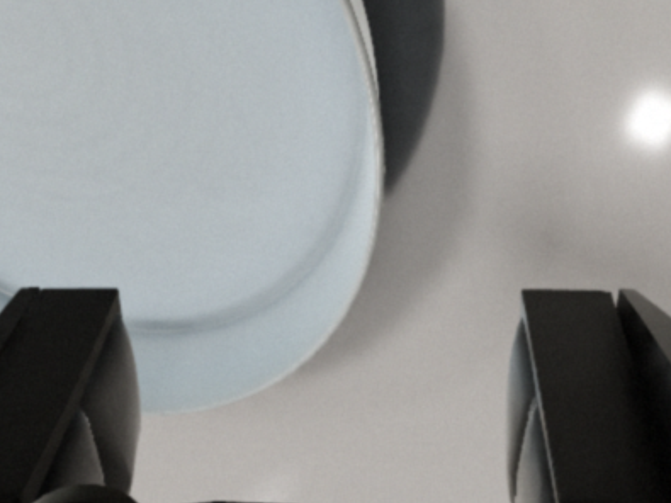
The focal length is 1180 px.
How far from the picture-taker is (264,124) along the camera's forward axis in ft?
0.769

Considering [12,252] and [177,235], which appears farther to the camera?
[12,252]

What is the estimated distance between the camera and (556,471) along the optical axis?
108 millimetres

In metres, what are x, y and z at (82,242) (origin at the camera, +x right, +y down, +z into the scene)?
(-0.059, -0.002, 0.278)

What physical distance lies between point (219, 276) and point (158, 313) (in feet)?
0.081

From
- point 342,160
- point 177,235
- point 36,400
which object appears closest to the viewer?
point 36,400

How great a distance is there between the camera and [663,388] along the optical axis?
11.5cm

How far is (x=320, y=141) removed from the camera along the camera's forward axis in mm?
231

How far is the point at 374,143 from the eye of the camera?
0.201 meters

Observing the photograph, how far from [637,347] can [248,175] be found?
130 mm

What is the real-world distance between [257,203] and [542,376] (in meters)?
0.132

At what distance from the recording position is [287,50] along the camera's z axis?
221 millimetres

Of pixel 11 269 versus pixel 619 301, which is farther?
pixel 11 269

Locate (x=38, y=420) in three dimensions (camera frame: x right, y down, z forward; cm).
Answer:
(-2.9, 1.7, 11.8)

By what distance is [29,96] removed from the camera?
0.835ft

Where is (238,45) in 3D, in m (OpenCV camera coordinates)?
(-0.018, -0.039, 0.224)

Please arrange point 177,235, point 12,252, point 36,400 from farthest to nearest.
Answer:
1. point 12,252
2. point 177,235
3. point 36,400

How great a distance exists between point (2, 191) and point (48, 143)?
23 millimetres

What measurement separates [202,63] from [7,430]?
4.96 inches

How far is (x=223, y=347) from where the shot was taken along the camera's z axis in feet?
0.890

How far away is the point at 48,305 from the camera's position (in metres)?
0.142

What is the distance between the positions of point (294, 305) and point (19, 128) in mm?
72

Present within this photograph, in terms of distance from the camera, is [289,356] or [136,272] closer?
[289,356]
